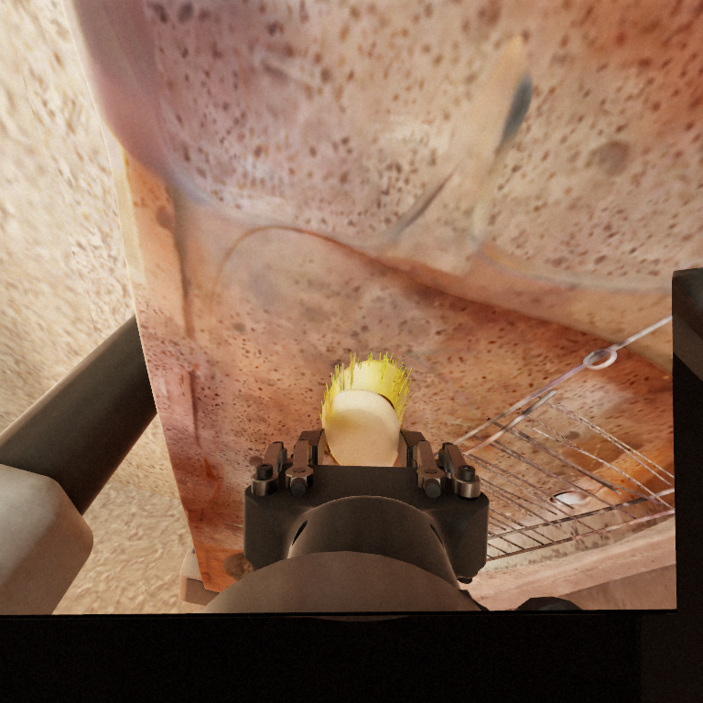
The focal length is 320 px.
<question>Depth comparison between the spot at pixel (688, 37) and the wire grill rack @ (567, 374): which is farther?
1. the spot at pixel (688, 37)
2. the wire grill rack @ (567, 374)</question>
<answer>2. the wire grill rack @ (567, 374)</answer>
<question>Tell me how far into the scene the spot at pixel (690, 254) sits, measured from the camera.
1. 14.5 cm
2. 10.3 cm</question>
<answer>1. 14.5 cm</answer>
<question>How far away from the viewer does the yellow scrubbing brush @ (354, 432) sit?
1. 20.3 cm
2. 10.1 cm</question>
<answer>1. 20.3 cm</answer>
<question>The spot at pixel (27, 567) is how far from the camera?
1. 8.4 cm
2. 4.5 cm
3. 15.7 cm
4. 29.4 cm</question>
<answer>4. 29.4 cm</answer>
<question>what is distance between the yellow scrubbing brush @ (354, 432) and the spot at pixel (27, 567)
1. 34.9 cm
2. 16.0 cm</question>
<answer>1. 34.9 cm</answer>
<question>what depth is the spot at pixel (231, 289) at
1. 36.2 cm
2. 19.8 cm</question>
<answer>2. 19.8 cm</answer>
